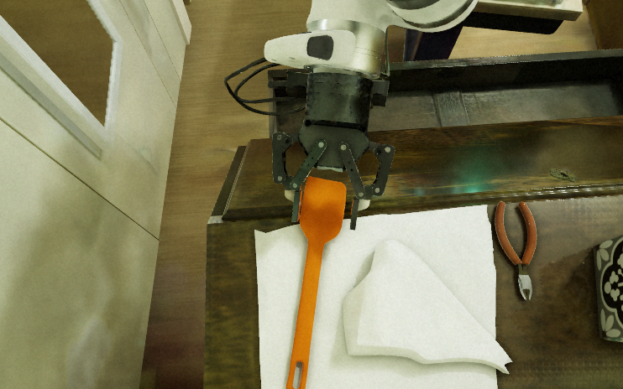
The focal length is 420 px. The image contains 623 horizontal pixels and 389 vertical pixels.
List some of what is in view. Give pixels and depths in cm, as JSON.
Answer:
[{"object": "spatula", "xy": [331, 199], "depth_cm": 54.6}, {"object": "pliers", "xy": [531, 234], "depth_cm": 52.5}]

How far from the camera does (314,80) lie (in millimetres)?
451

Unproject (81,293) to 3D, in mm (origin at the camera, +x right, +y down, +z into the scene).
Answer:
(-590, 256, 1072)

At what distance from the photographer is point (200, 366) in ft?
4.825

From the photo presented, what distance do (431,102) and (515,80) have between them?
22.0cm

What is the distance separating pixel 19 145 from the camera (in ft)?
2.738

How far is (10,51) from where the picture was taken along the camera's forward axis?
756 millimetres

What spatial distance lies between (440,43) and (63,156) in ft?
3.406

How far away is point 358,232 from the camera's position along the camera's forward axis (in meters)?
0.538

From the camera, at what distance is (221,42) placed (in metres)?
1.977

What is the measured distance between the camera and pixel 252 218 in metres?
0.554

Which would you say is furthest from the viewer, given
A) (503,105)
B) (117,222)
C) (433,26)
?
(117,222)

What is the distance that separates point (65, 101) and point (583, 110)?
1.219m

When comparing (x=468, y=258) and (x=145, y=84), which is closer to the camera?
(x=468, y=258)

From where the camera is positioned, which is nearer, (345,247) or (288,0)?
(345,247)

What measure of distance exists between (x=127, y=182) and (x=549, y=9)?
1288 millimetres

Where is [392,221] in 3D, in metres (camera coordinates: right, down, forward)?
(0.106, 0.036, 0.542)

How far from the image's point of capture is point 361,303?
0.476m
